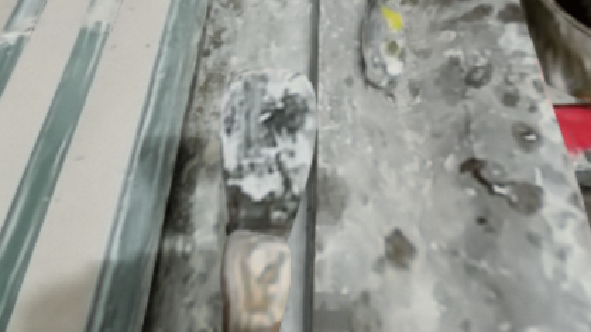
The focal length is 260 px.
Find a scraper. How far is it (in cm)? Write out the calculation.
Position in the image: (378, 48)
Edges: (364, 19), (403, 20)
Size in the image = sqrt((403 - 364)^2 + (20 - 19)^2) = 39 px
Real size ≈ 2.9 cm
Depth = focal length * real size / size in the image = 260 * 2.9 / 39 = 19.3 cm
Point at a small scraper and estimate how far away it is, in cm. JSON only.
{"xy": [251, 139], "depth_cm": 11.4}
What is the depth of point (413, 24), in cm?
23.0
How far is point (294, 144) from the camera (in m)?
0.111
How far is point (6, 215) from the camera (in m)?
0.167
